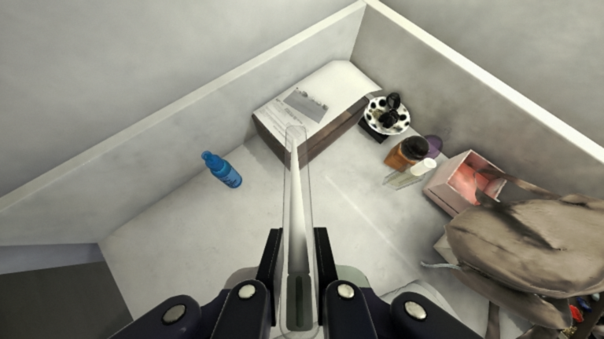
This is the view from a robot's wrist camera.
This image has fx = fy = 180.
1. What is the Euclidean distance between the clear perfume bottle located at 399,182 and the blue spray bottle located at 230,179, in centimeters? Digits only.
30.1
2. Which is closer to the camera if you compare the clear perfume bottle located at 399,182 and the taupe bag located at 565,249?
taupe bag
3. What's the depth to the blue spray bottle located at 230,179, in centimeters? Digits only.
31.3
4. Is the black hair tie located at 395,116 farther from the camera than the spot at 99,63, or is it the other way around?
black hair tie located at 395,116
5. Is the spot at 32,224 farther from the camera than the spot at 492,117, or is it the other way around?
spot at 492,117
6. Does the spot at 541,138 appear closer to the camera than the spot at 30,114 in this picture?
No
7. Kindly provide the distance between the taupe bag located at 565,249 and the black hair tie located at 395,116. In centimeters, please. Digits only.
27.9
8. Looking from the camera, how much further away is the spot at 189,150 than the spot at 355,270, in centimeters? Digits only.
23.1
